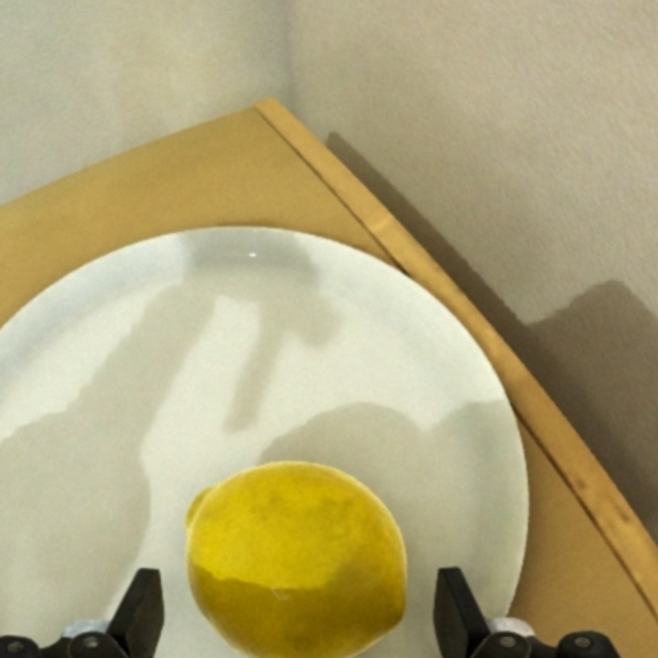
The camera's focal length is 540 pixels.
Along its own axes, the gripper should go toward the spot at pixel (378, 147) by 3 in right and 9 in up.
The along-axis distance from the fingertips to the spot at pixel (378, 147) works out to 13 in.
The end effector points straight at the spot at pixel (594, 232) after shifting 7 in right and 5 in up.
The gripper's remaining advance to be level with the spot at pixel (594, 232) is 5 in.
